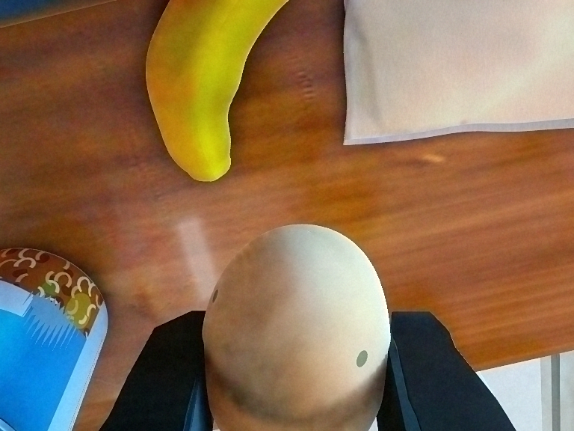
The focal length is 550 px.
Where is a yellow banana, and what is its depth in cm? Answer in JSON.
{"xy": [187, 67], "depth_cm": 16.0}
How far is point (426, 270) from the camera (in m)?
0.228
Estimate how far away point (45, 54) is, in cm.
18.3
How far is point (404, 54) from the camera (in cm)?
18.8
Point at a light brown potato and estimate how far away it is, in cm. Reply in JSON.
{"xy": [323, 351], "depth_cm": 9.7}
